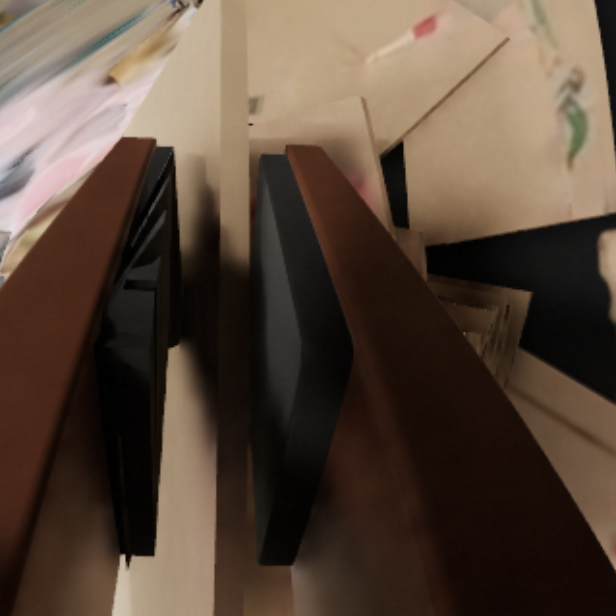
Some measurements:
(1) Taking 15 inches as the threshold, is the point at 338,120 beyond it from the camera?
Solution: No.
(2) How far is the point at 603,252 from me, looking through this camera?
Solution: Around 7.3 inches.
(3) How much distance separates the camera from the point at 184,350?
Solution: That's 2.7 inches.
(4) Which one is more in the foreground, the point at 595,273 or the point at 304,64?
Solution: The point at 595,273 is closer to the camera.
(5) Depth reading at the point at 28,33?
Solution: Approximately 13.0 inches.
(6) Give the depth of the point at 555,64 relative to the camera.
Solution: Estimated at 7.5 inches.
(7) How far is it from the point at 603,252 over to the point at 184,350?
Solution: Around 6.8 inches, point to point.
